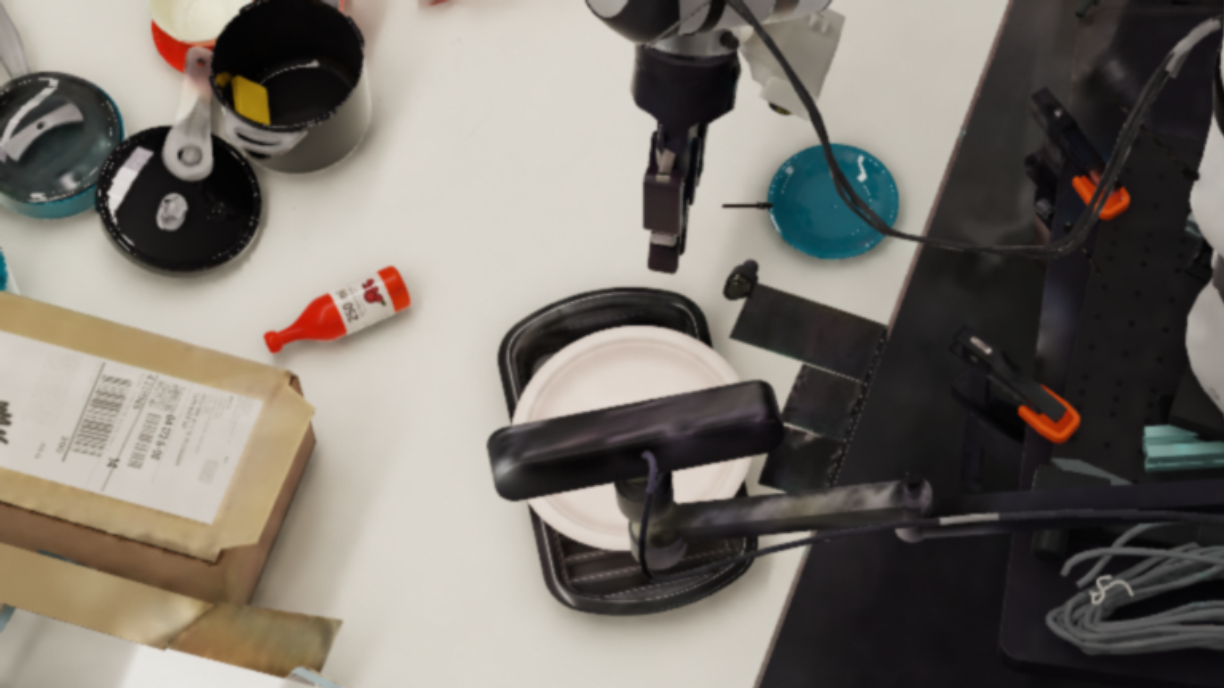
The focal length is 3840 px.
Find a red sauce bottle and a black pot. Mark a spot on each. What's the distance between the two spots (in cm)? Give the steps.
Red sauce bottle: pixel (379, 288), depth ≈ 280.9 cm
Black pot: pixel (292, 37), depth ≈ 290.4 cm
Difference in the image plane ≈ 20.8 cm
Depth difference = 290.4 − 280.9 = 9.5 cm
Total distance = √(difference in the image plane² + depth difference²) = √(20.8² + 9.5²) = 22.9 cm
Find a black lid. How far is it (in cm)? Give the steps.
Position in the image: (155, 173)
Edges: (94, 199), (235, 148)
Apparent size = √((235 − 94)² + (199 − 148)²) = 150 px
Real size ≈ 11.5 cm
Depth = focal length × real size ÷ apparent size = 3840 × 11.5 ÷ 150 = 294.4 cm
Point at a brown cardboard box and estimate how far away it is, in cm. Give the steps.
Position in the image: (190, 503)
Edges: (120, 638), (202, 346)
Apparent size = √((202 − 120)² + (638 − 346)²) = 303 px
Real size ≈ 21.8 cm
Depth = focal length × real size ÷ apparent size = 3840 × 21.8 ÷ 303 = 276.3 cm
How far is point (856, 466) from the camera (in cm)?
363.4
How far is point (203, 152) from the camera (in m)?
2.859
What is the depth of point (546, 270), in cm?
285.3
